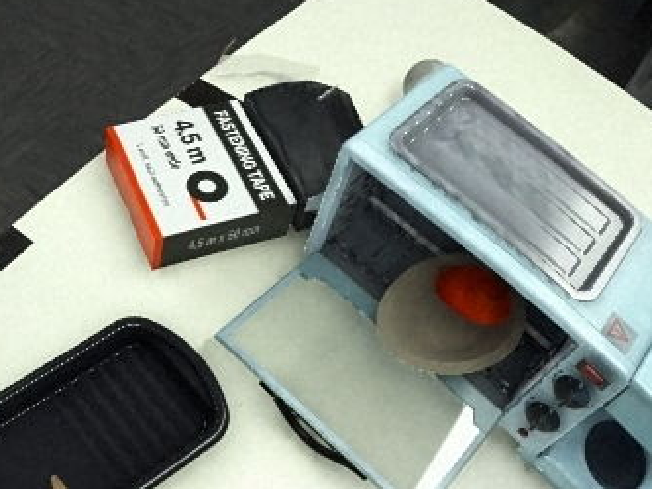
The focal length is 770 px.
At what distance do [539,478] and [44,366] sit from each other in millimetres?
506

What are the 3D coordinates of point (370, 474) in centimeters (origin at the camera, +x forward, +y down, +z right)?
(65.6, 20.0, 4.2)

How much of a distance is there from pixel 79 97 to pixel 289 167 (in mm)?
1297

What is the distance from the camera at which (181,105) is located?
93.2cm

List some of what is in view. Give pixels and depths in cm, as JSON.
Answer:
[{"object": "light blue toaster oven", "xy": [601, 413], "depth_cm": 76.5}, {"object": "black baking tray", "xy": [73, 427], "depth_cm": 65.9}]

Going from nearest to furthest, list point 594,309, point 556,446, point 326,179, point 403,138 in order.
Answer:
point 594,309
point 403,138
point 556,446
point 326,179

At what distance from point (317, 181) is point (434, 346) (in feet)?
0.72

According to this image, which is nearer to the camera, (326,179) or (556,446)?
(556,446)

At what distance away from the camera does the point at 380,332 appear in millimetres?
736

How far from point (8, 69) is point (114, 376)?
1535 millimetres

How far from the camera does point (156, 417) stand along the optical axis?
2.251 feet

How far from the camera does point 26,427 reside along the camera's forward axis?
64.9 cm

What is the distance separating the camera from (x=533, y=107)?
1103 millimetres

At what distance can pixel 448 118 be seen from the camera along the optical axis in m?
0.73

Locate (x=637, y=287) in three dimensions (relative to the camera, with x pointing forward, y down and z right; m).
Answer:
(0.657, 0.033, 0.281)

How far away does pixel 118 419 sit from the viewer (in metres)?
0.68

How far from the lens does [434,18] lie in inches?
46.17
